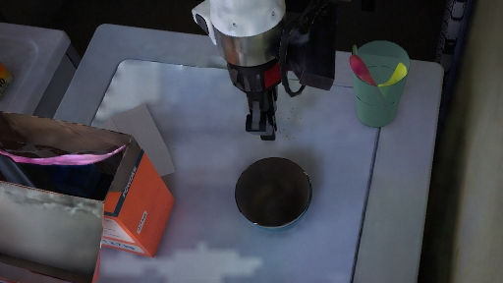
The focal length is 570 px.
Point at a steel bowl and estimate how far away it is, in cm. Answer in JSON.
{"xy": [266, 202], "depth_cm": 91.8}
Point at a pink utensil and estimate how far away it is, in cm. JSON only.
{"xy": [354, 61], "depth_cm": 86.5}
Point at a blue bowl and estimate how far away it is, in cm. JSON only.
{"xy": [265, 229], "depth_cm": 85.5}
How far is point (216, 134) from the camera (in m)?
1.00
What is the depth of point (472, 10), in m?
1.28
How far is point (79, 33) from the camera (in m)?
2.46
